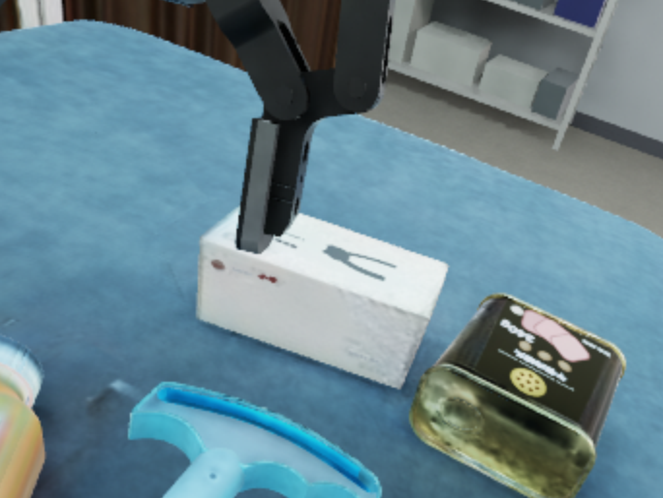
Point (555, 299) and the white box at (311, 276): distance (mm)? Answer in JSON.
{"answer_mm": 225}

Which sits closer to the camera, point (154, 270) or the white box at (311, 276), in this frame? Answer in JSON.
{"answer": "white box at (311, 276)"}

Which of these is closer to the viewer: point (101, 245) or point (2, 142)? Answer in JSON.
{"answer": "point (101, 245)"}

depth of point (555, 299)
Use mm. Answer in JSON.
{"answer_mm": 484}

